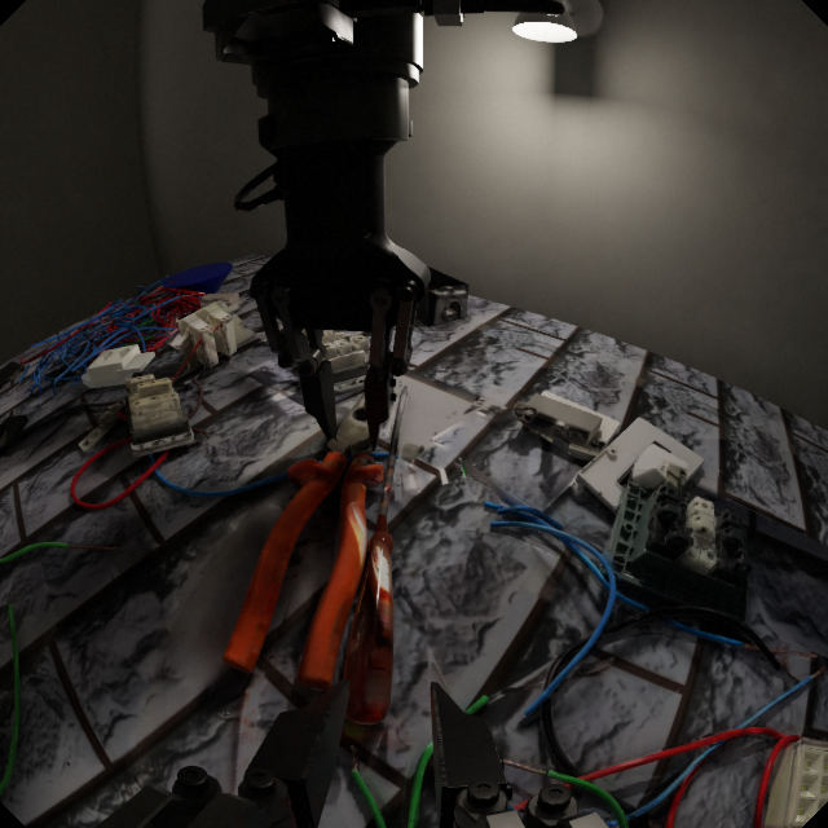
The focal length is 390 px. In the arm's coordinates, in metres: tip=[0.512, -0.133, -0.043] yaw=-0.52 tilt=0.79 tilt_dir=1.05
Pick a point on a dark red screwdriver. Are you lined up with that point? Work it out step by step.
Dark red screwdriver: at (375, 630)
Spot straight below the gripper: (393, 706)
Offset right in the picture ≈ -0.007 m
Offset up in the picture ≈ 0.029 m
Picture right, in the arm's axes = (cos(yaw), sin(yaw)) = (cos(-0.52), sin(-0.52)) = (0.868, -0.497)
Picture up, in the arm's axes = (-sin(yaw), cos(yaw)) = (0.497, 0.868)
Move = offset right × picture right + offset up × picture up = -0.007 × (0.868, -0.497) + 0.029 × (0.497, 0.868) = (0.008, 0.029) m
Goal = tip + move = (0.512, -0.133) + (0.008, 0.029) = (0.520, -0.104) m
Distance to move = √(0.008² + 0.029²) = 0.030 m
Lined up (within 0.02 m)? 0.030 ≥ 0.02, so no
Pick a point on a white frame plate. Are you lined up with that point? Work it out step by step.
White frame plate: at (630, 450)
Spot straight below the gripper: (393, 706)
Offset right in the picture ≈ 0.163 m
Offset up in the picture ≈ 0.151 m
Picture right, in the arm's axes = (cos(yaw), sin(yaw)) = (cos(-0.52), sin(-0.52)) = (0.868, -0.497)
Picture up, in the arm's axes = (-sin(yaw), cos(yaw)) = (0.497, 0.868)
Move = offset right × picture right + offset up × picture up = 0.163 × (0.868, -0.497) + 0.151 × (0.497, 0.868) = (0.217, 0.050) m
Goal = tip + move = (0.512, -0.133) + (0.217, 0.050) = (0.729, -0.083) m
Distance to move = √(0.217² + 0.050²) = 0.223 m
Lined up (within 0.02 m)? 0.223 ≥ 0.02, so no
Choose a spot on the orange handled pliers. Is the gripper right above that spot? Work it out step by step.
Orange handled pliers: at (282, 541)
Spot straight below the gripper: (393, 706)
Offset right in the picture ≈ -0.058 m
Offset up in the picture ≈ 0.076 m
Picture right, in the arm's axes = (cos(yaw), sin(yaw)) = (cos(-0.52), sin(-0.52)) = (0.868, -0.497)
Picture up, in the arm's axes = (-sin(yaw), cos(yaw)) = (0.497, 0.868)
Move = offset right × picture right + offset up × picture up = -0.058 × (0.868, -0.497) + 0.076 × (0.497, 0.868) = (-0.013, 0.095) m
Goal = tip + move = (0.512, -0.133) + (-0.013, 0.095) = (0.499, -0.038) m
Distance to move = √((-0.013)² + 0.095²) = 0.096 m
Lined up (within 0.02 m)? 0.096 ≥ 0.02, so no
